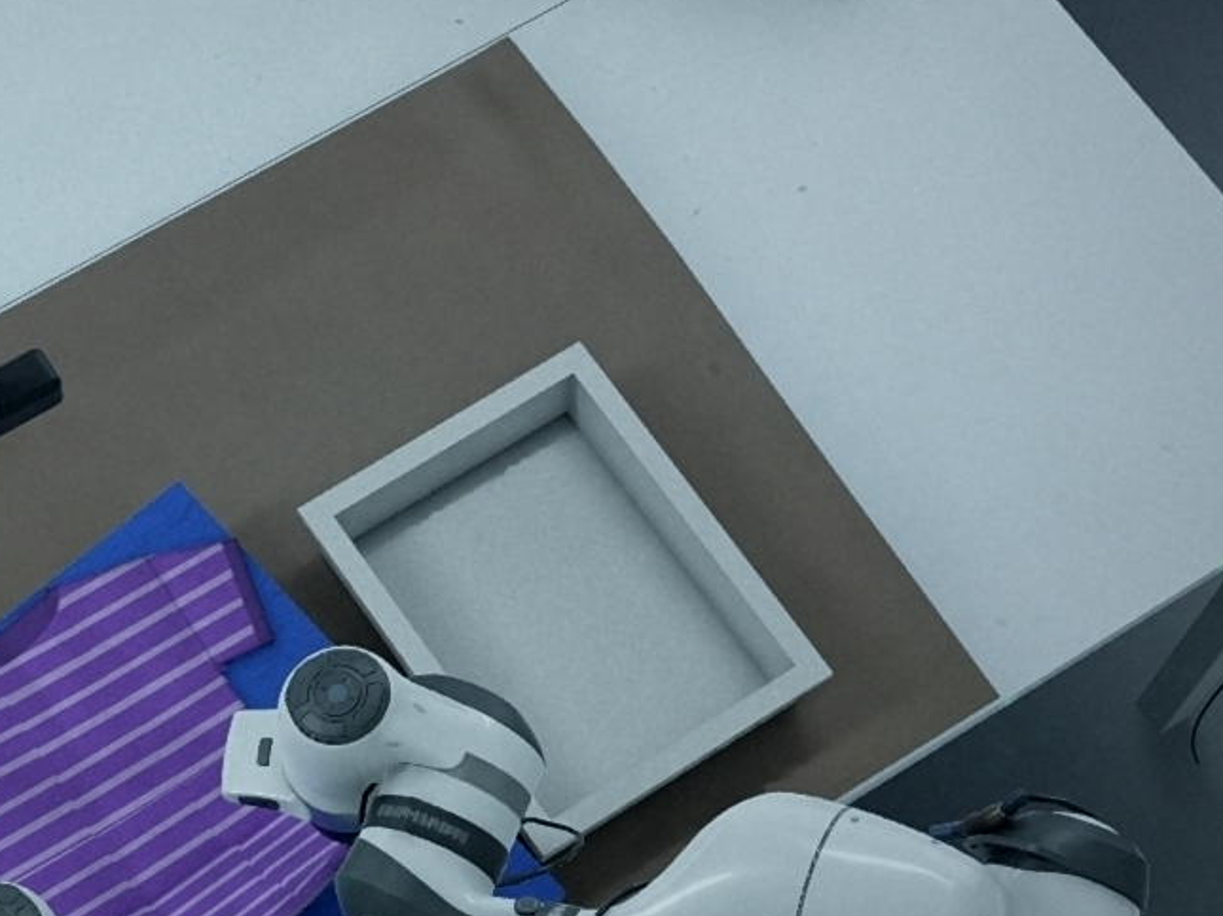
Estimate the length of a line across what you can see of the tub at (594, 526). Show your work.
Actual size ≈ 37.2 cm
Edges: (443, 423), (688, 769)
Apparent size = √((688 − 443)² + (769 − 423)²) = 424 px
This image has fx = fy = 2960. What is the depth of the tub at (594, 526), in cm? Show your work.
Depth = focal length × actual size / apparent size = 2960 × 37.2 / 424 = 259.7 cm
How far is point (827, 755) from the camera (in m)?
2.537
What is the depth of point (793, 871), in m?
1.839
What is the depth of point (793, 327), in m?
2.686
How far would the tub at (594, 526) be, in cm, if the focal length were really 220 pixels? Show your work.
Depth = focal length × actual size / apparent size = 220 × 37.2 / 424 = 19.3 cm
